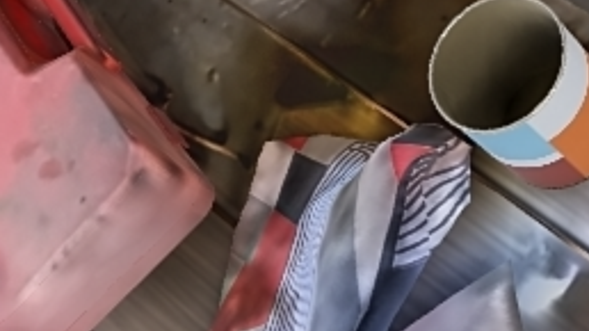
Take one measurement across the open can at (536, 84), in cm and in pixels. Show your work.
Physical size ≈ 9.8 cm
Edges: (478, 143), (578, 43)
Apparent size = √((578 - 478)² + (143 - 43)²) = 141 px
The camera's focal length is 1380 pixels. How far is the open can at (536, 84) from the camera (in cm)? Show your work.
Distance = focal length · physical size / apparent size = 1380 · 9.8 / 141 = 95.9 cm
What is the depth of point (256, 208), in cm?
116.3
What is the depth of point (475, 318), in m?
1.005
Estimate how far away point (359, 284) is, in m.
1.017
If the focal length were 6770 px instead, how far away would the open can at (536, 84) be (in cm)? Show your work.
Distance = focal length · physical size / apparent size = 6770 · 9.8 / 141 = 470.5 cm
